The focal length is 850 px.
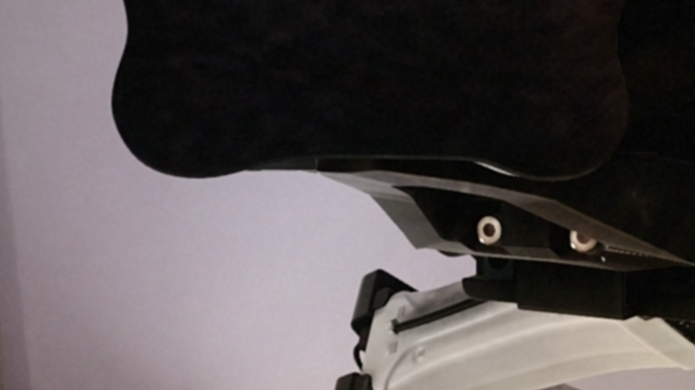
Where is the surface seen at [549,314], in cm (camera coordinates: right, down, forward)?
(8.4, 5.0, 35.3)

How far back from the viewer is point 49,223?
38.21 inches

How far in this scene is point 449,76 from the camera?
11.6cm

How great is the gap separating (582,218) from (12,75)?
915mm

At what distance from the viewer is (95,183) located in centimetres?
93.8

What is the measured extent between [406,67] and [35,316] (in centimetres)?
97.3

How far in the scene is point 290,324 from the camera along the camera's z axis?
884mm

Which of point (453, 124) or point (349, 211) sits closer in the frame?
point (453, 124)

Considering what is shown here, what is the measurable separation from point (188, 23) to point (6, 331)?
39.39 inches

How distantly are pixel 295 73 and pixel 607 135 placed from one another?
0.04 meters

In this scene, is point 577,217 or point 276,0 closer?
point 276,0

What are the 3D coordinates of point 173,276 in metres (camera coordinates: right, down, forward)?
(-0.188, 0.088, 0.924)

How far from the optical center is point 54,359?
1.00 meters

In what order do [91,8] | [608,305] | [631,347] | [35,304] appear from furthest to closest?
[35,304]
[91,8]
[631,347]
[608,305]

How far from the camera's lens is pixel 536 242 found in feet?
0.57

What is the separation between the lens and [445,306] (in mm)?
414

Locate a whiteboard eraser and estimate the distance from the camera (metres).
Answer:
[504, 13], 0.116 metres

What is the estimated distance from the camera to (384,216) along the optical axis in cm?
82.6
